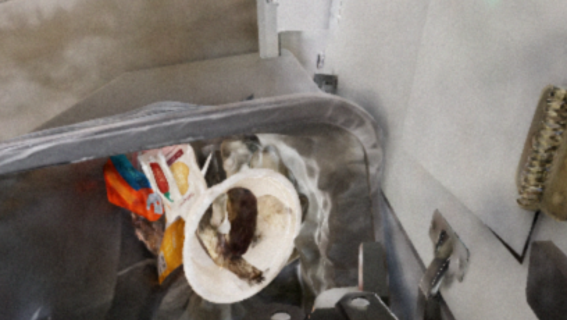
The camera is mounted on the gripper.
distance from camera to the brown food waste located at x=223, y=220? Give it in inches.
21.8 inches.
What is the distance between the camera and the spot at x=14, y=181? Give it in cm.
47.0 centimetres.
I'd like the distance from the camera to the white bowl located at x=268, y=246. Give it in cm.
61.7 centimetres.
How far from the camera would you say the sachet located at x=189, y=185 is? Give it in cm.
59.1 centimetres.
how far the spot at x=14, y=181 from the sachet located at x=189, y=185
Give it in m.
0.175 metres.
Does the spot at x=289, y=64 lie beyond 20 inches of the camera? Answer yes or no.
Yes.
